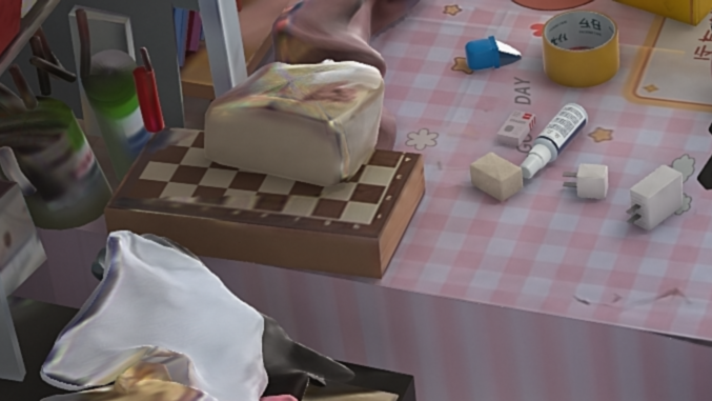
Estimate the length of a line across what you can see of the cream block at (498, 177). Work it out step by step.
Real span ≈ 5.6 cm
Edge pixels: (471, 163), (519, 189)
Span in the image = √((519 − 471)² + (189 − 163)²) = 55 px
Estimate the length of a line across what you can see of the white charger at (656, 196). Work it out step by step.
Real span ≈ 6.5 cm
Edge pixels: (631, 216), (682, 177)
Span in the image = √((682 − 631)² + (216 − 177)²) = 64 px
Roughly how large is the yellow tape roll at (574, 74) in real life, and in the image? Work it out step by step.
Real span ≈ 8.1 cm
Edge pixels: (542, 50), (618, 47)
Span in the image = √((618 − 542)² + (50 − 47)²) = 76 px
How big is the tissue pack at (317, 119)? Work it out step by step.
Real span ≈ 17.0 cm
Edge pixels: (211, 102), (378, 130)
Span in the image = √((378 − 211)² + (130 − 102)²) = 169 px
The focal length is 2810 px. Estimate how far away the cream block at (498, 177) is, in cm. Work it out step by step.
Distance = focal length × real span / span in the image = 2810 × 5.6 / 55 = 286.1 cm
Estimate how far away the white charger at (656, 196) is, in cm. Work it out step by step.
Distance = focal length × real span / span in the image = 2810 × 6.5 / 64 = 285.4 cm
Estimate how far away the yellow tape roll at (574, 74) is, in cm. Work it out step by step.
Distance = focal length × real span / span in the image = 2810 × 8.1 / 76 = 299.5 cm
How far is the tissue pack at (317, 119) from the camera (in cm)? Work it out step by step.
Distance = focal length × real span / span in the image = 2810 × 17.0 / 169 = 282.7 cm
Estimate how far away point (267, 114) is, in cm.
280.8
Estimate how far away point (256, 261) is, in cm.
282.5
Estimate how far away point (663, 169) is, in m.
2.849
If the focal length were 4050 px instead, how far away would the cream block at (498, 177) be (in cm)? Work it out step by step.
Distance = focal length × real span / span in the image = 4050 × 5.6 / 55 = 412.4 cm
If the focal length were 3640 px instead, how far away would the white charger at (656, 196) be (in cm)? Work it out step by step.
Distance = focal length × real span / span in the image = 3640 × 6.5 / 64 = 369.7 cm
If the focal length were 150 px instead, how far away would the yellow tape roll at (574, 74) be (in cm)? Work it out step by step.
Distance = focal length × real span / span in the image = 150 × 8.1 / 76 = 16.0 cm
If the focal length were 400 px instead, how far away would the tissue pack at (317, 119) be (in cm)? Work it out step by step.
Distance = focal length × real span / span in the image = 400 × 17.0 / 169 = 40.2 cm
